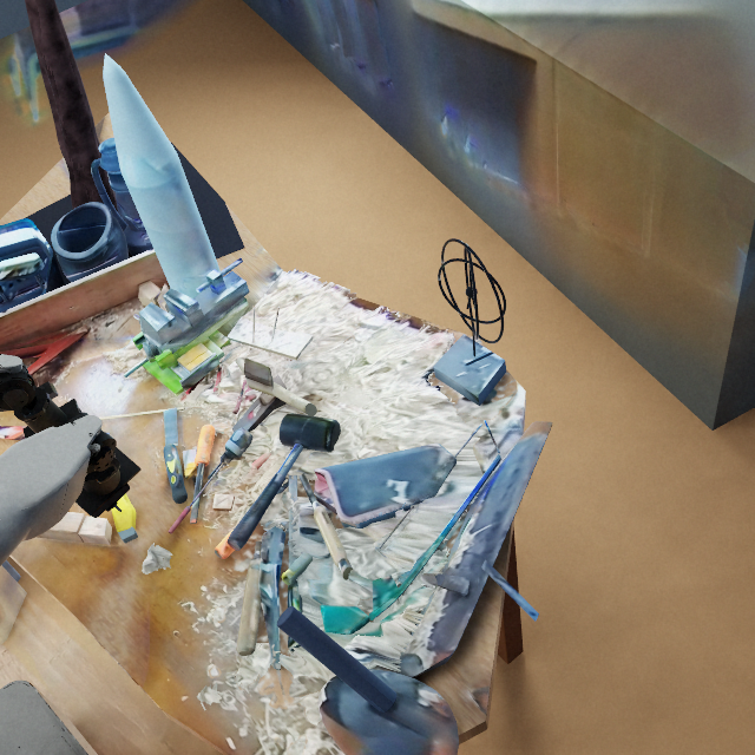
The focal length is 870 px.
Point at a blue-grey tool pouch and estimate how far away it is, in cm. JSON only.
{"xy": [363, 485], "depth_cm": 140.4}
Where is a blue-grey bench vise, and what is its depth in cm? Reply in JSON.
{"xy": [182, 332], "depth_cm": 166.3}
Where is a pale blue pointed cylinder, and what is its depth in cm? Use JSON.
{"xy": [159, 161], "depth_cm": 157.5}
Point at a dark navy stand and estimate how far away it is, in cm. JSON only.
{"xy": [358, 709], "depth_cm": 117.2}
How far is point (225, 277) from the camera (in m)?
1.760
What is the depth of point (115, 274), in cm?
179.6
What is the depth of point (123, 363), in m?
1.742
